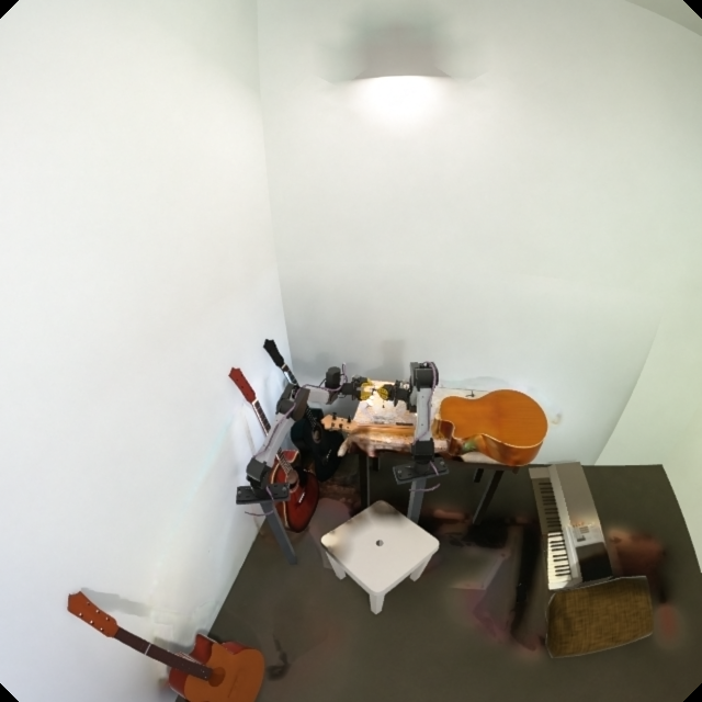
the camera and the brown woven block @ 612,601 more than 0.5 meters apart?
yes
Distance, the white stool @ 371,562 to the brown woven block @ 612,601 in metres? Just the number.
1.27
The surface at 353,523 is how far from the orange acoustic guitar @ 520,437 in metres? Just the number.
0.77
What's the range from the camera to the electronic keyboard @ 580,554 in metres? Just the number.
1.24
